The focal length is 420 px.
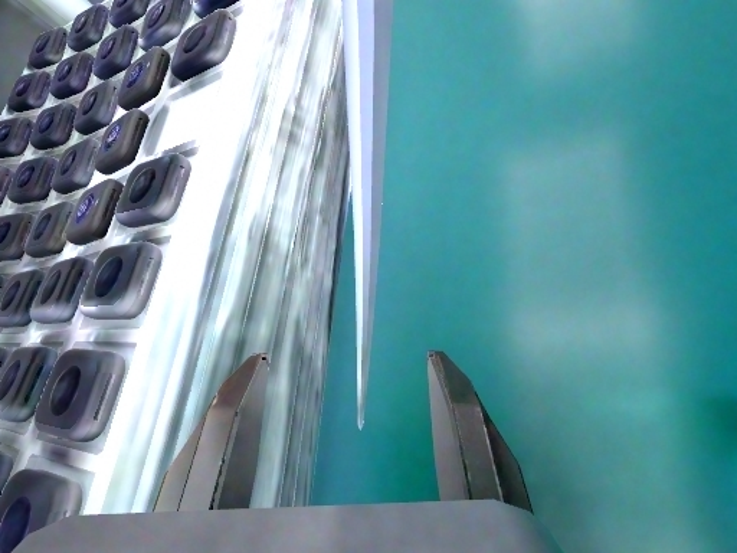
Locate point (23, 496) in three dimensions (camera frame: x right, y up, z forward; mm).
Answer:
(-149, -95, 184)

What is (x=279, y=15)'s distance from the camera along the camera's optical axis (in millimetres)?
274

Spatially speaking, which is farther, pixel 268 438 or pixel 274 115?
pixel 274 115

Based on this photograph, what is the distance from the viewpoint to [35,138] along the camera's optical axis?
0.381 m

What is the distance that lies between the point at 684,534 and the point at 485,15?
1.119ft

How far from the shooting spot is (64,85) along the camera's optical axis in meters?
0.391

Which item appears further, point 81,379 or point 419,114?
point 419,114

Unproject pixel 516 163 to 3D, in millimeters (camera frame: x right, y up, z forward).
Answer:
(91, 70, 262)

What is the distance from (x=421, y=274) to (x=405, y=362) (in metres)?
0.056

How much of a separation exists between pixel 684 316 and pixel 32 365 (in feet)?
1.068

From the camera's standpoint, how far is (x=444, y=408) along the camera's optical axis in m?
0.111

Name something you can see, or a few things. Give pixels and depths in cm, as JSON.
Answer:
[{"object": "white board", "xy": [367, 25], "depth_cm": 2.1}, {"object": "dark grey watch case", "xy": [100, 200], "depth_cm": 26.4}, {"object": "tray", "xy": [269, 136], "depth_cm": 26.3}]

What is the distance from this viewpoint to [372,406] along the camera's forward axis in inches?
9.85

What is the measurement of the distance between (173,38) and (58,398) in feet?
0.885

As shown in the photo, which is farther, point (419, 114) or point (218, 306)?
point (419, 114)

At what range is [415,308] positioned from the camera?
0.260 m

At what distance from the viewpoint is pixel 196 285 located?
213mm

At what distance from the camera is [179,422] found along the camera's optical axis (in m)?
0.203
